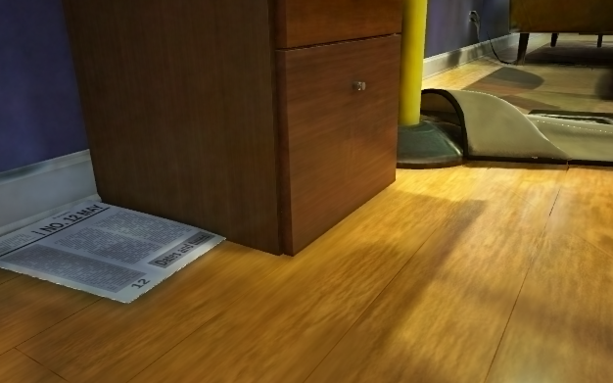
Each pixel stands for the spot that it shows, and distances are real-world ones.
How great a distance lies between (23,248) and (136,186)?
0.19 meters

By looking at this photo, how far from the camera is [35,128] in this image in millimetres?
741

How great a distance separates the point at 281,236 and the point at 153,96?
0.894 feet

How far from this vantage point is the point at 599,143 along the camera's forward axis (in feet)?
3.48

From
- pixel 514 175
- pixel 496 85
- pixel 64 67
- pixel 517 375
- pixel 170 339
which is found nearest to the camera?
pixel 517 375

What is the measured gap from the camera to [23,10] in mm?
695

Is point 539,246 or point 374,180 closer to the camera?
point 539,246

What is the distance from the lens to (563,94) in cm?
170.1

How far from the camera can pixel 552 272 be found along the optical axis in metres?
0.60

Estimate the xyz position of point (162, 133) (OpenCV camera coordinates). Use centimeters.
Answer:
(-21.1, -8.4, 69.9)

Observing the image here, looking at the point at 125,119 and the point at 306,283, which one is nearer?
the point at 306,283

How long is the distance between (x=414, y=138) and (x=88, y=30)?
0.66 metres

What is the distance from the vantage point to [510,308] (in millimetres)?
529

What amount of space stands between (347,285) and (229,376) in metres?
0.19

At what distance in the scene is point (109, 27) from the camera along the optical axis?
2.264 ft

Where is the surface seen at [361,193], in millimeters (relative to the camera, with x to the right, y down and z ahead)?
(92, 3, 799)

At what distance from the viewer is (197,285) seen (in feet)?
1.92
